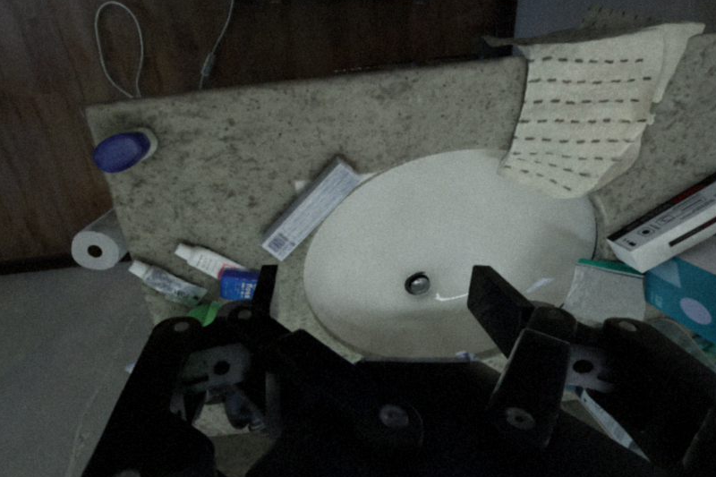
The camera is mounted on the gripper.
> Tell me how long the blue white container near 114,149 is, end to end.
2.6 inches
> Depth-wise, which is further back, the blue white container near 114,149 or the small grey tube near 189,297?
the small grey tube
